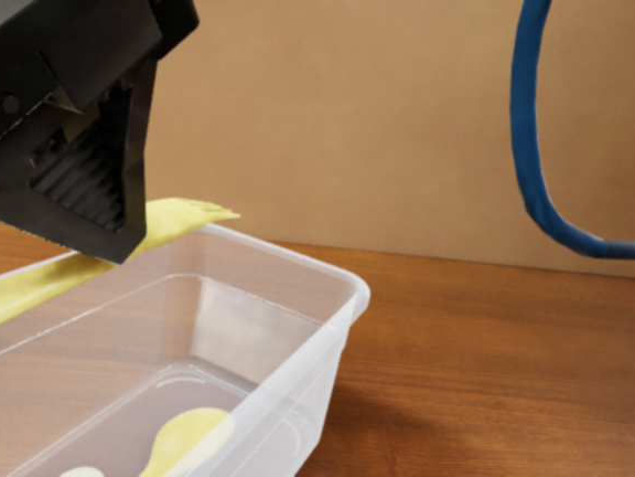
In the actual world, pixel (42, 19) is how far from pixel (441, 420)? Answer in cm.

32.0

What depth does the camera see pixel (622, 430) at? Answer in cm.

35.5

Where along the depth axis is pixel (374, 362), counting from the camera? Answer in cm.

38.7

